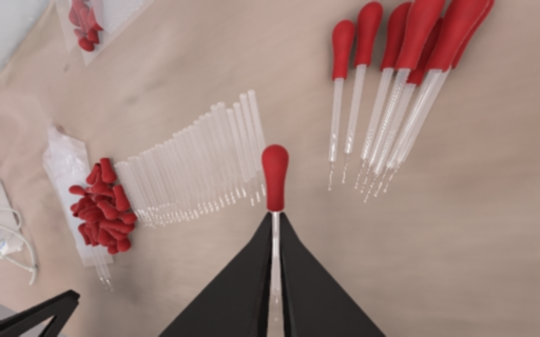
In this image, the dropper at (422, 8) sits on the gripper's right.
In this image, the glass tube at (196, 167) sits on the gripper's left.
The axial distance from the jaws to the glass tube at (196, 167) is 0.078 meters.
Ignoring sideways offset, the dropper at (422, 8) is ahead of the fingertips along the tool axis by 0.042 meters.
